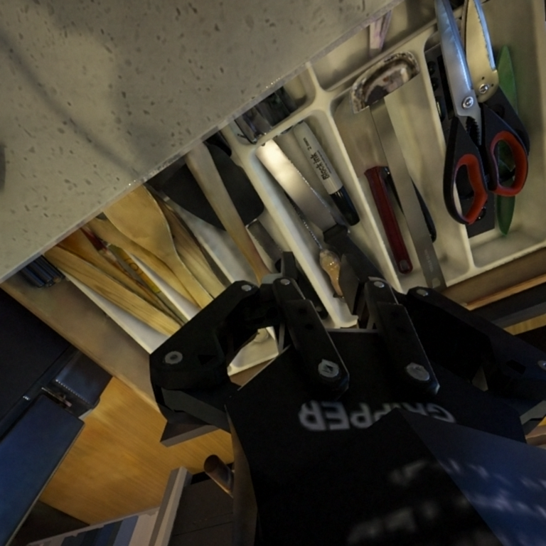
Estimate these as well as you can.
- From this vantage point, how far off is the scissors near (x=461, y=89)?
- Roughly 248 millimetres from the viewpoint.
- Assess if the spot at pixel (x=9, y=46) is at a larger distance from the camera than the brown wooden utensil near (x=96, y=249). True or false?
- false
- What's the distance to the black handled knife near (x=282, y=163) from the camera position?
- Close to 311 millimetres.
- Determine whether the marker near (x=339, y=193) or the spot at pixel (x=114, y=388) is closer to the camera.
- The marker near (x=339, y=193) is nearer the lens.
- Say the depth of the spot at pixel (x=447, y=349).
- Somewhere near 112 millimetres.
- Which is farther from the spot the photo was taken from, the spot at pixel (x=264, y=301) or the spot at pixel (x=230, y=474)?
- I think the spot at pixel (x=230, y=474).
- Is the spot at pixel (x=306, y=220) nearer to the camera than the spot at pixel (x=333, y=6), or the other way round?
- The spot at pixel (x=333, y=6) is nearer.
